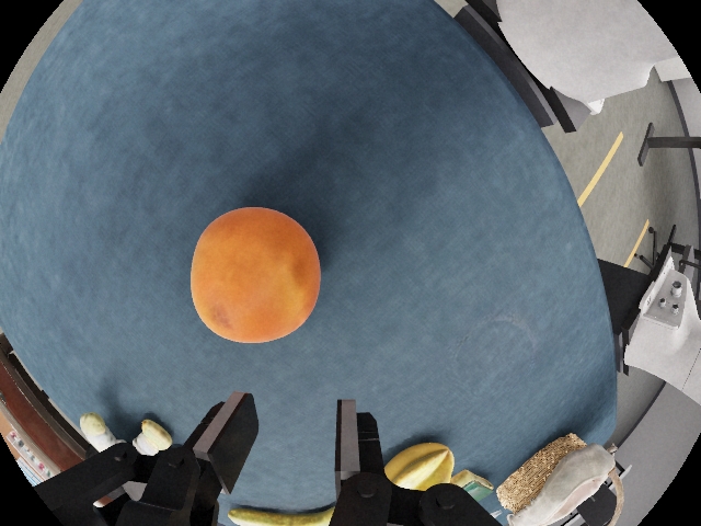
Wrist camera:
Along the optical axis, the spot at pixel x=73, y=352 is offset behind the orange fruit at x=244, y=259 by 7.0 centimetres.
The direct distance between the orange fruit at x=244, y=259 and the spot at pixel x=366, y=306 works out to 11.1 centimetres.
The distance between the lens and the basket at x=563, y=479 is 21.3 centimetres.
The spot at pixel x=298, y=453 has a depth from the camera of 23.3 centimetres.
